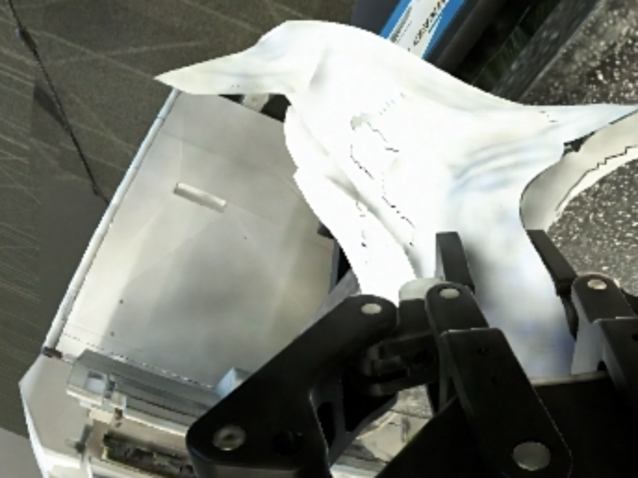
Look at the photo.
1. What's the spatial distance between the spot at x=583, y=343 and the white tissue at pixel x=433, y=141, in inches?
3.6 inches.
2. Determine whether the spot at x=223, y=454 is positioned farther from the camera than the white tissue at pixel x=433, y=141.
No.
3. From this vantage point, how far off is the spot at x=97, y=243, in inches?
33.5 inches.
4. Determine whether the spot at x=561, y=312 is positioned farther from the camera than the spot at x=447, y=4.
No.
5. Determine whether the spot at x=583, y=343 is located at a distance greater than 7 inches from the camera.
No.
